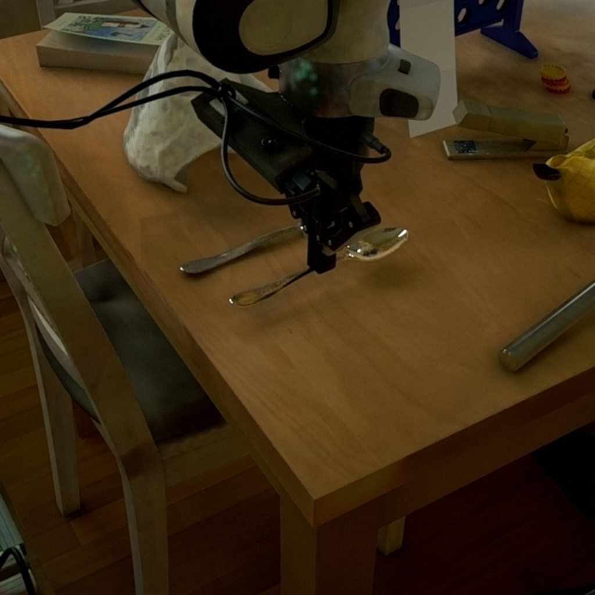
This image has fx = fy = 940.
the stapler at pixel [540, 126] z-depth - 41.8 in.
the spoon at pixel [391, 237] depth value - 36.7 in.
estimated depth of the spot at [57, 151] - 42.9 in.
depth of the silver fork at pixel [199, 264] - 36.4 in.
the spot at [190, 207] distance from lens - 39.5 in.
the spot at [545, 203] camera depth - 39.9 in.
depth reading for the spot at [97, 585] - 59.0 in.
